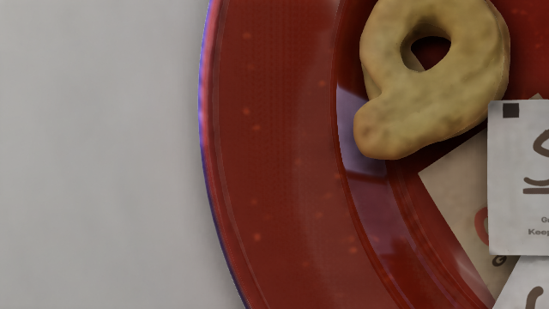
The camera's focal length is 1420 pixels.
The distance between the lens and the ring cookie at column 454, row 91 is 365 mm.
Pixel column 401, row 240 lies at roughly 367 mm from the camera.
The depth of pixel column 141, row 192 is 388 mm.
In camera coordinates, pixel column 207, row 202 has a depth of 385 mm.
